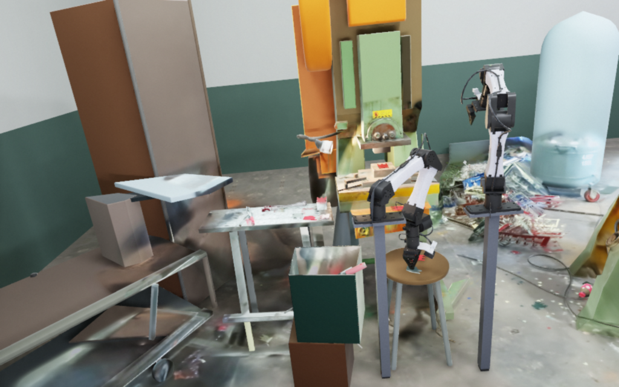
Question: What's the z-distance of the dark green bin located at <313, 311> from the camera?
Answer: 1.78 m.

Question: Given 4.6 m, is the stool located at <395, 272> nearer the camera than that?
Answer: Yes.

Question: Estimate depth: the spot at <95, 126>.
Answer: 2.43 m.

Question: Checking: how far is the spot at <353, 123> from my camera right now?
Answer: 2.23 m.

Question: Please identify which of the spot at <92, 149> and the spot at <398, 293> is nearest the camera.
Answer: The spot at <398, 293>.

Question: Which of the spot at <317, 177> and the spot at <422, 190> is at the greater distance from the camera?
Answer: The spot at <317, 177>.

